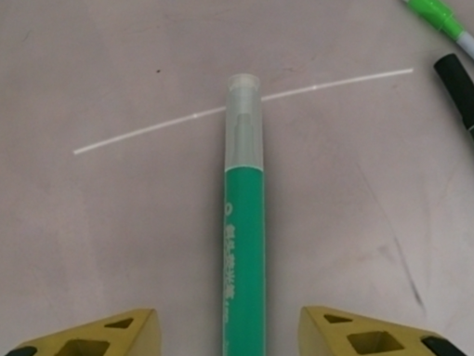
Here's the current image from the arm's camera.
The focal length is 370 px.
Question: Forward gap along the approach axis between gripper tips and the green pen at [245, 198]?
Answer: 1.8 inches.

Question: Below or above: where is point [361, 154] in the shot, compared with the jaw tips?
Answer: Above.

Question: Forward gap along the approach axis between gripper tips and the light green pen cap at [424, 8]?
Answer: 4.9 inches.

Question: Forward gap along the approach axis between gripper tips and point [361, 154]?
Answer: 2.8 inches.

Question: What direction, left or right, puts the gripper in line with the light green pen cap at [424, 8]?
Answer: Right.

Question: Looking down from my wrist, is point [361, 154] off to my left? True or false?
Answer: False.

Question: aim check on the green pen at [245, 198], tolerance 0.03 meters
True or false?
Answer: True.

